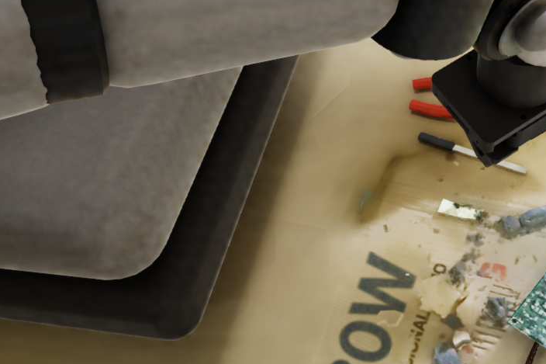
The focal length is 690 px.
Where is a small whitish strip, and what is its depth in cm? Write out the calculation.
Pixel: (465, 211)
Edge pixels: (439, 205), (480, 219)
Size in pixels = √((480 − 439)² + (219 − 205)²) = 43 px
True size ≈ 3.9 cm
Depth = focal length × true size ÷ size in pixels = 690 × 3.9 ÷ 43 = 62.6 cm
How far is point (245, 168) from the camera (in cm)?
59.1
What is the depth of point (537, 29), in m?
0.34
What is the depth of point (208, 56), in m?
0.26
